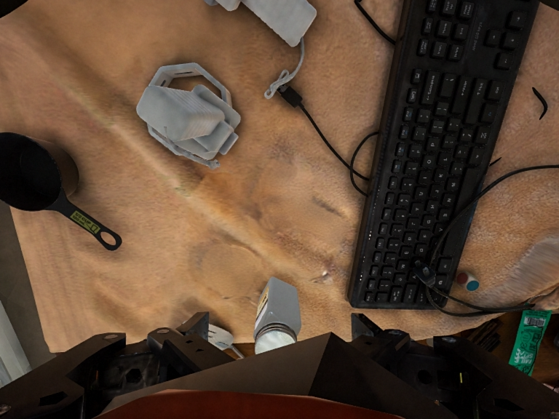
Please identify which of the black keyboard @ 434,55 and the black cable @ 427,278 is nearest the camera. The black keyboard.
Please identify which of the jar @ 279,302 and the grey plastic gadget @ 176,110 is nearest the camera. The grey plastic gadget.
Please identify which of point 136,20 and the small cube @ 464,281 is nearest the camera. Point 136,20.
Please identify which of point 405,38 and the black round container @ 28,169 is nearest the camera. Point 405,38.
Need the farther of point 514,381 and point 340,135 from the camera. Point 340,135.
Tell me how far into the scene point 464,92 sits, measured from the camera. Answer in millimeters. 273 millimetres.
For this image, is point 259,125 less than 150 millimetres away from the camera? Write 1 for yes and 0 for no. 0
How much distance separates the camera from point 207,201? Answer in millimeters. 314 millimetres.
